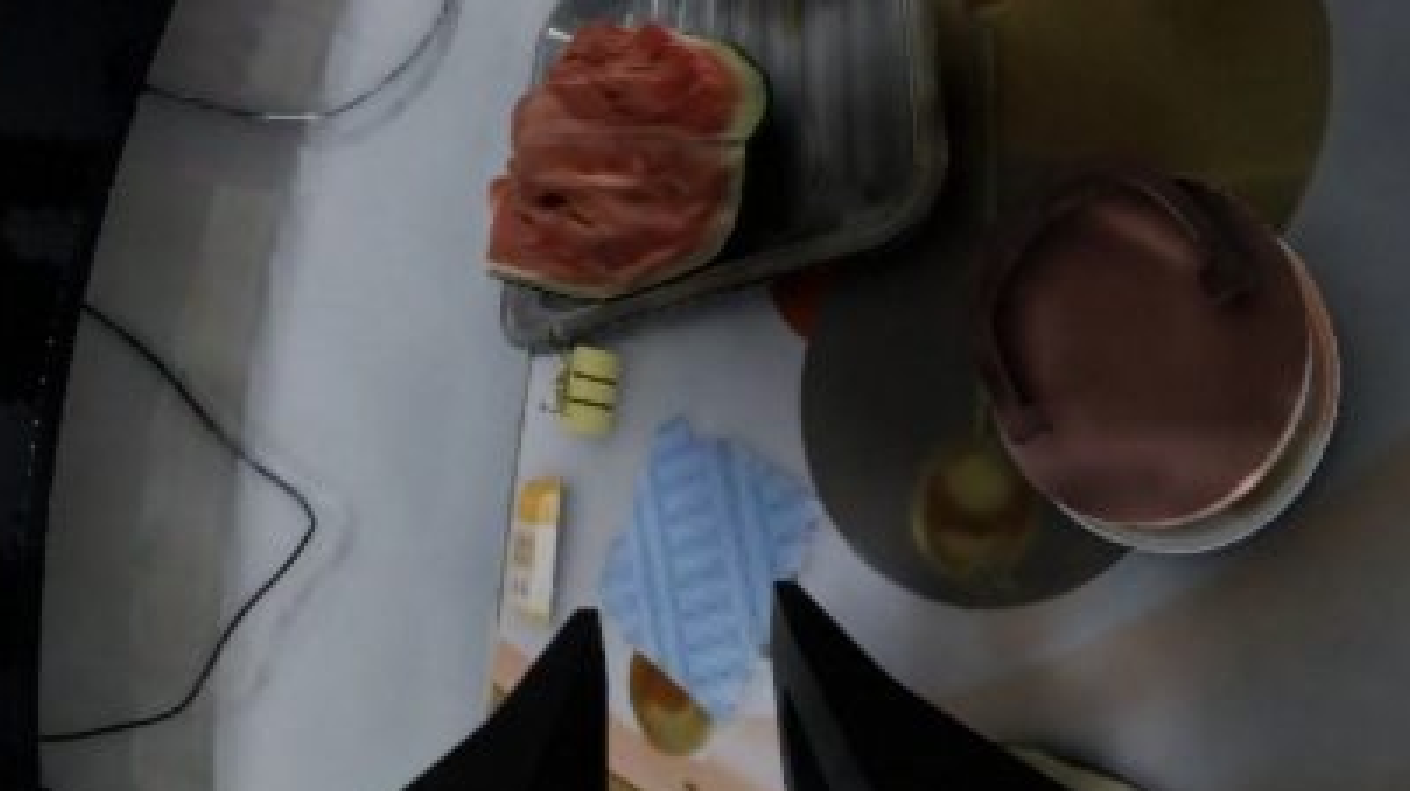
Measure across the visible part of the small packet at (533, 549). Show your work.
Actual size ≈ 9.2 cm
Edges: (528, 618), (540, 480)
Size in pixels = √((540 - 528)² + (618 - 480)²) = 139 px
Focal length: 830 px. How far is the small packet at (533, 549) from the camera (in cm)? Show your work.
Depth = focal length · actual size / size in pixels = 830 · 9.2 / 139 = 54.9 cm
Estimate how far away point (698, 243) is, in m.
0.434
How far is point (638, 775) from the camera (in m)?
0.435
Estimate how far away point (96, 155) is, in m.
0.410
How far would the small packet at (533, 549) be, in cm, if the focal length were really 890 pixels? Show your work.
Depth = focal length · actual size / size in pixels = 890 · 9.2 / 139 = 58.9 cm
